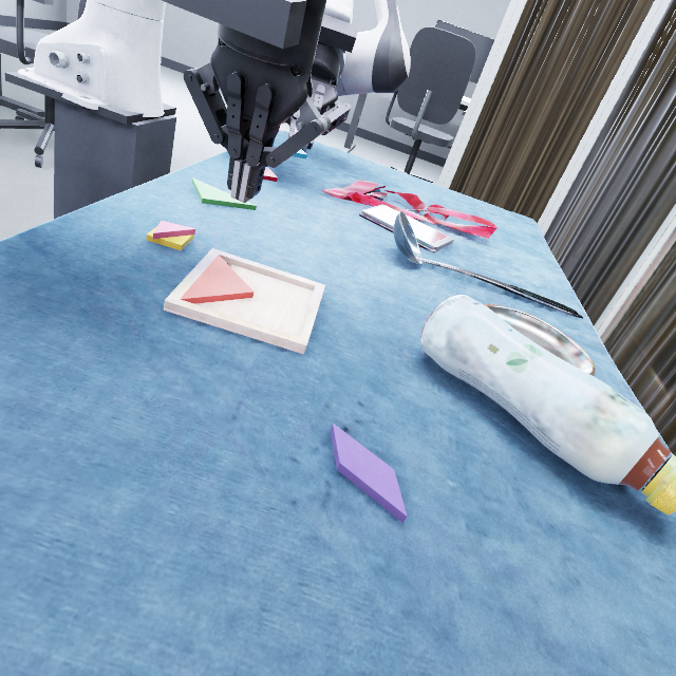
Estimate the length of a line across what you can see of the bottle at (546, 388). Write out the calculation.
Physical span ≈ 5.9 cm
Edge pixels: (521, 423), (566, 361)
Apparent span = √((566 − 521)² + (423 − 361)²) = 77 px
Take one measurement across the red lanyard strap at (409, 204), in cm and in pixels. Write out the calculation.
Physical span ≈ 25.9 cm
Edge pixels: (345, 187), (497, 228)
Apparent span = √((497 − 345)² + (228 − 187)²) = 157 px
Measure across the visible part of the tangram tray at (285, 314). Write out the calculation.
Physical span ≈ 11.5 cm
Edge pixels: (185, 278), (314, 319)
Apparent span = √((314 − 185)² + (319 − 278)²) = 135 px
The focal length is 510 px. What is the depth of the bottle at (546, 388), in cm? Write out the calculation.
Distance from the camera = focal length × physical span / apparent span = 510 × 5.9 / 77 = 39.1 cm
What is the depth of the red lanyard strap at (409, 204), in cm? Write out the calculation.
Distance from the camera = focal length × physical span / apparent span = 510 × 25.9 / 157 = 84.1 cm
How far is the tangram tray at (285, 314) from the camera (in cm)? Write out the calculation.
Distance from the camera = focal length × physical span / apparent span = 510 × 11.5 / 135 = 43.4 cm
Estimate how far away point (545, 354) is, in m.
0.395
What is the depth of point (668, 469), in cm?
33.9
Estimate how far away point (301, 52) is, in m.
0.370
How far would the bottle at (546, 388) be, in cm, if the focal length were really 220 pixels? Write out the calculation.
Distance from the camera = focal length × physical span / apparent span = 220 × 5.9 / 77 = 16.9 cm
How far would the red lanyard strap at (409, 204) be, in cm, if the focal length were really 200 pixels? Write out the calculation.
Distance from the camera = focal length × physical span / apparent span = 200 × 25.9 / 157 = 33.0 cm
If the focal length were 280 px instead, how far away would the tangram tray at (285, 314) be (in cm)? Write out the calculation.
Distance from the camera = focal length × physical span / apparent span = 280 × 11.5 / 135 = 23.9 cm
